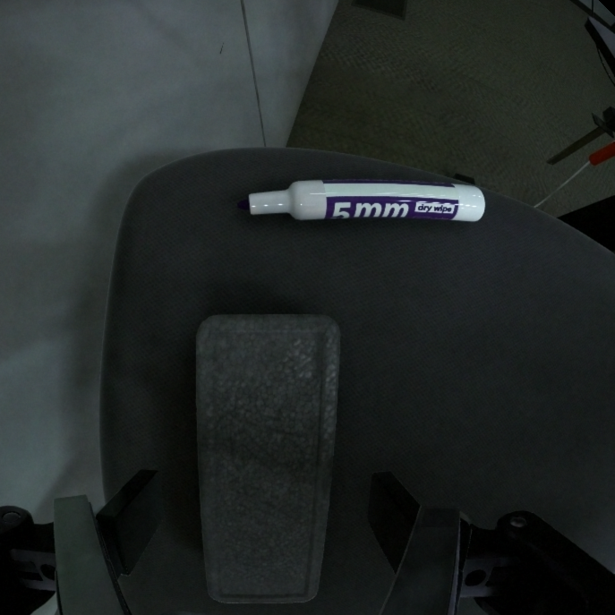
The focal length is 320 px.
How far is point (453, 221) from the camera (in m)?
0.139
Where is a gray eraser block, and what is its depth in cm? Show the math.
Pixel: (262, 491)
Edge pixels: (197, 458), (333, 458)
Size in the image = 333 − 197 = 136 px
Physical size ≈ 4.8 cm
Distance from the camera = focal length × physical size / size in the image = 320 × 4.8 / 136 = 11.3 cm
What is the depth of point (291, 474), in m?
0.109
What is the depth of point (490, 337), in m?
0.136
